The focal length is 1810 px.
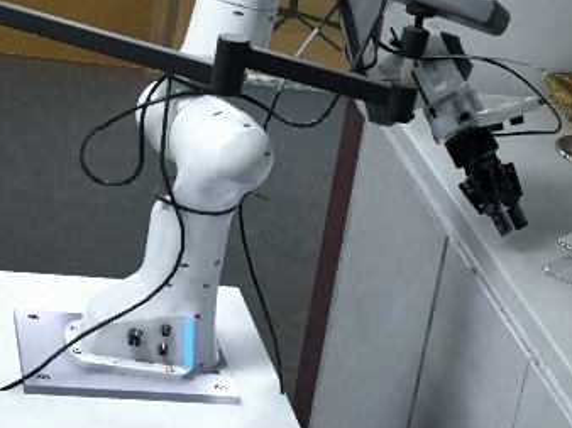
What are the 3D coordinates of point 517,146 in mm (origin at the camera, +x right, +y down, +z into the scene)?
(426, -125, 3345)

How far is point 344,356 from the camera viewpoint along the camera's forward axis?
11.887ft

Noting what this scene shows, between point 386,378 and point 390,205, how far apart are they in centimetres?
32.3

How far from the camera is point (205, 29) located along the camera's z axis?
94.93 inches

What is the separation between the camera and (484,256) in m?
2.839

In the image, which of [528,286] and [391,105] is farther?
[528,286]

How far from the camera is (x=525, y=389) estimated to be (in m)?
2.624

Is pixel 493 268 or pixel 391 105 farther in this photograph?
pixel 493 268

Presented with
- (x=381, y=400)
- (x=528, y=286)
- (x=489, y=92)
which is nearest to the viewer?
(x=528, y=286)

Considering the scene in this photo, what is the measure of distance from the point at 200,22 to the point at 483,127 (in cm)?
58.6

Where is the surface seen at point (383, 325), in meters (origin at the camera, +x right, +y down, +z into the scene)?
(0.180, 0.207, 3.359)

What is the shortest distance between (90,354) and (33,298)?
0.256 meters

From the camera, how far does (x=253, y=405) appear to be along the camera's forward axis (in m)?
2.527

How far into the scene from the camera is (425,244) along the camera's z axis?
313.8 centimetres

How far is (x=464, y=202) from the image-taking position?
3.014 meters

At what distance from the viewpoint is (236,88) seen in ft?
6.147

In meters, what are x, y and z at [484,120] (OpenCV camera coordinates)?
(0.301, -0.141, 2.741)

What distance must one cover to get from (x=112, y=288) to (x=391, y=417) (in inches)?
33.65

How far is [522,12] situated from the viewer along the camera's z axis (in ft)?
11.709

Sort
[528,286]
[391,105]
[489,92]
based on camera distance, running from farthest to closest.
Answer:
[489,92]
[528,286]
[391,105]

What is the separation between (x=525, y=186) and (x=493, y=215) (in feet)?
1.165

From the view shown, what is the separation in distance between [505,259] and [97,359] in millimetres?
674

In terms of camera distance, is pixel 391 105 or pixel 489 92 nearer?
pixel 391 105
